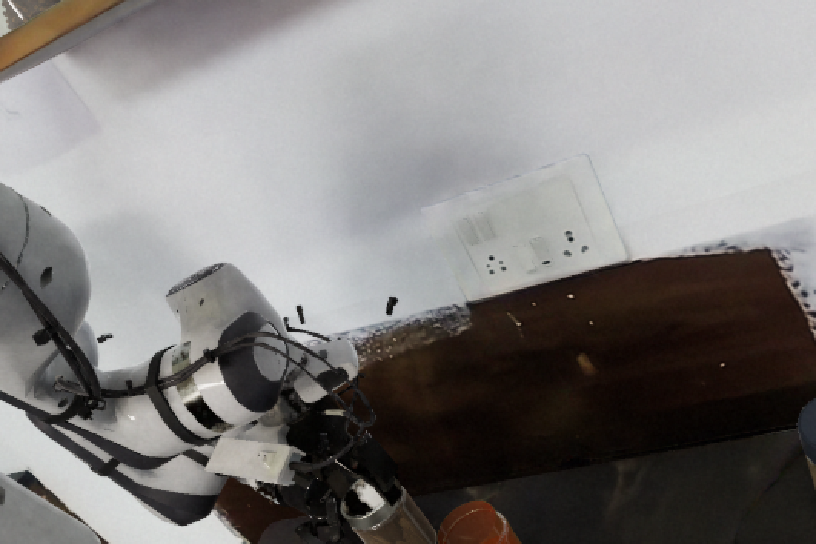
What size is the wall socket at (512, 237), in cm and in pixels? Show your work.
Real size ≈ 23.2 cm
Edge pixels: (445, 260), (608, 205)
Size in the image = √((608 − 445)² + (260 − 205)²) = 172 px
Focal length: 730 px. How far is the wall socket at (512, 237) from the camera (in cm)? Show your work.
Depth = focal length × real size / size in the image = 730 × 23.2 / 172 = 98.5 cm
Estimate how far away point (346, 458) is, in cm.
84.6
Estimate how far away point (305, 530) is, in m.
0.961
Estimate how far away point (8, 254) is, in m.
0.449
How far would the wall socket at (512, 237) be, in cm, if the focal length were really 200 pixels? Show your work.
Depth = focal length × real size / size in the image = 200 × 23.2 / 172 = 27.0 cm
